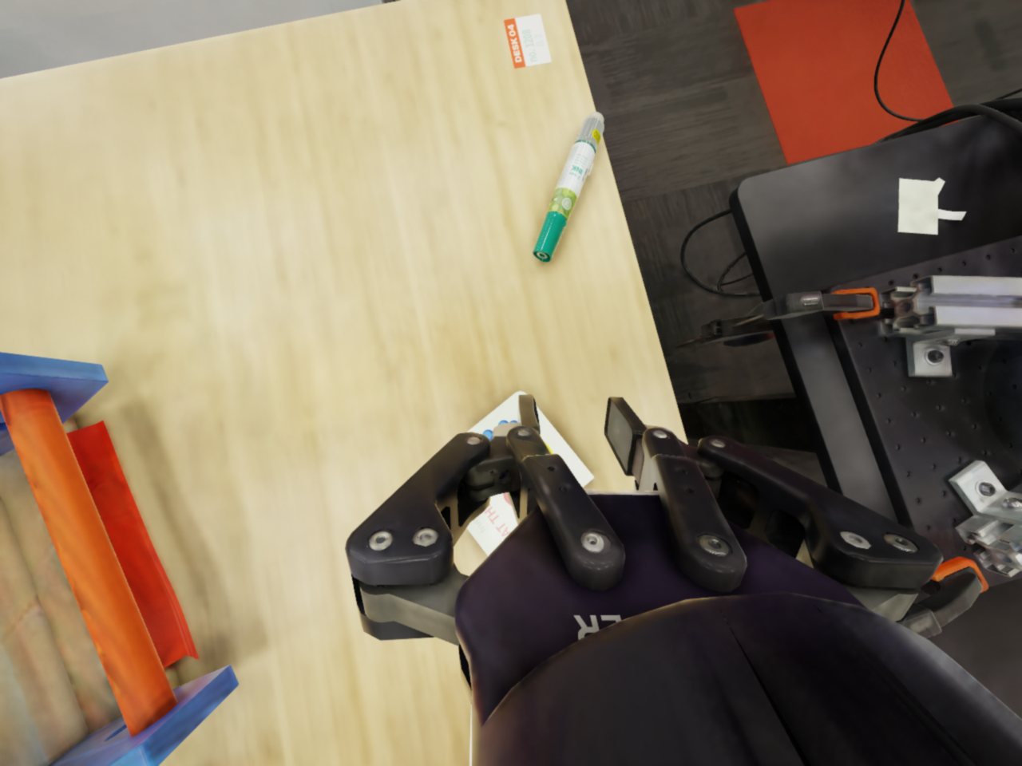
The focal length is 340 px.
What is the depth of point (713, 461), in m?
0.12
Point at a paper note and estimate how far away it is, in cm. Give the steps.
Position in the image: (917, 199)
Endpoints: (932, 181), (932, 234)
Apparent span = 234 − 181 = 53 px
Actual span ≈ 5.8 cm
Depth = focal length × actual span ÷ apparent span = 340 × 5.8 ÷ 53 = 37.2 cm
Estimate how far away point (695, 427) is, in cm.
70.9
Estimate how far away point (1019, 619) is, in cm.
31.9
